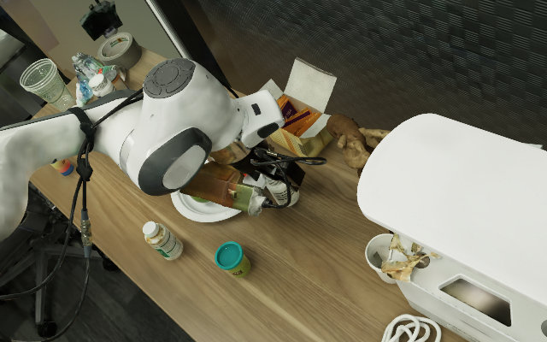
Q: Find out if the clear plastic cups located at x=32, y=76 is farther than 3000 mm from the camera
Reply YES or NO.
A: NO.
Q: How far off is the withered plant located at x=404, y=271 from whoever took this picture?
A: It's roughly 666 mm from the lens.
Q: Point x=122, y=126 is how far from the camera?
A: It's roughly 697 mm from the lens.
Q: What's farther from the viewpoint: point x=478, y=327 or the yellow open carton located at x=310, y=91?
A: The yellow open carton located at x=310, y=91 is further away.
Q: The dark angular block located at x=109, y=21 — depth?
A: Somewhere near 1469 mm.
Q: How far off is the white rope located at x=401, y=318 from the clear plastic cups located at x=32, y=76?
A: ~1078 mm
